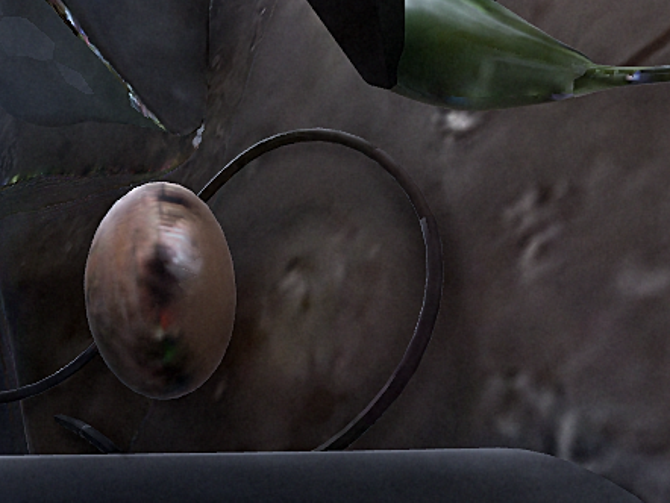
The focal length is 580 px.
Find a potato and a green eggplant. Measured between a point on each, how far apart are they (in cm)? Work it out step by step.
Potato: at (161, 237), depth ≈ 18.7 cm
Green eggplant: at (467, 58), depth ≈ 14.4 cm
Gap across the image ≈ 9.7 cm
Depth gap = 18.7 − 14.4 = 4.3 cm
Straight-line distance = √(gap across the image² + depth gap²) = √(9.7² + 4.3²) = 10.6 cm
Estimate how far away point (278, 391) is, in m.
0.211
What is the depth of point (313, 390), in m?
0.203
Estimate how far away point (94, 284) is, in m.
0.183
